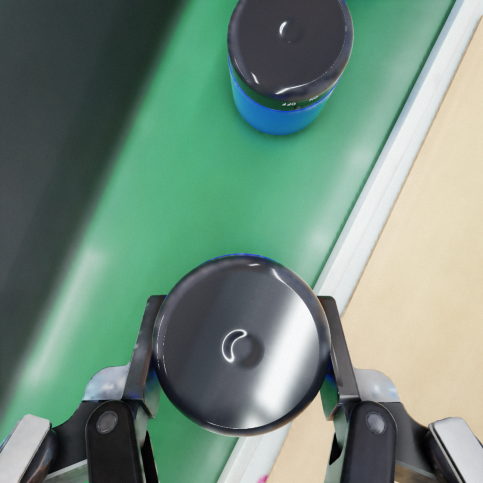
- I'd like to know the width of the blue speaker at (248, 362). In cm, please. Use a full sentence.
- To fit around the blue speaker at (248, 362), the fingers should spread 5.6 cm.
- At what distance from the camera does the blue speaker at (248, 362) appear, in cm? Use a full sentence.
- The scene depth at the blue speaker at (248, 362) is 9.3 cm.
